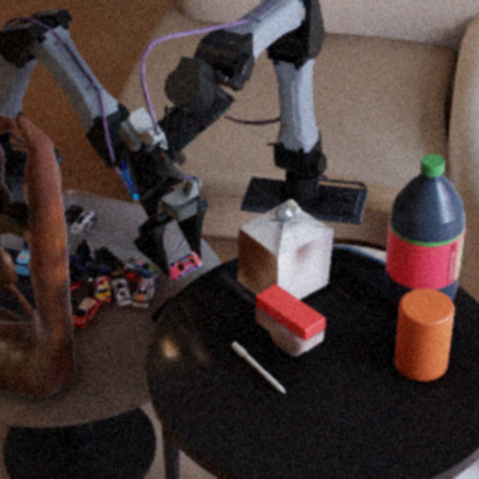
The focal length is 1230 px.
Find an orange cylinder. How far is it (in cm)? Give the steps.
Position in the image: (424, 346)
Edges: (418, 380), (428, 288)
Apparent size = √((428 − 418)² + (380 − 288)²) = 93 px
True size ≈ 12.7 cm
Distance from the camera = focal length × true size ÷ apparent size = 1230 × 12.7 ÷ 93 = 168.0 cm
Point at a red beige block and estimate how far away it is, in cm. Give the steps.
Position in the image: (304, 331)
Edges: (256, 300), (318, 344)
Apparent size = √((318 − 256)² + (344 − 300)²) = 76 px
True size ≈ 10.8 cm
Distance from the camera = focal length × true size ÷ apparent size = 1230 × 10.8 ÷ 76 = 174.8 cm
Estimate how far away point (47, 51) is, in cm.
211.9
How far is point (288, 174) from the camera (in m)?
2.29
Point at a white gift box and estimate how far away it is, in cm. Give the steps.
Position in the image: (295, 259)
Edges: (238, 243), (330, 252)
Apparent size = √((330 − 238)² + (252 − 243)²) = 92 px
True size ≈ 13.7 cm
Distance from the camera = focal length × true size ÷ apparent size = 1230 × 13.7 ÷ 92 = 183.2 cm
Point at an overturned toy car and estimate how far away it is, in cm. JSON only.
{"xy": [113, 262], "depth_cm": 220.8}
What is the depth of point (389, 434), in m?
1.62
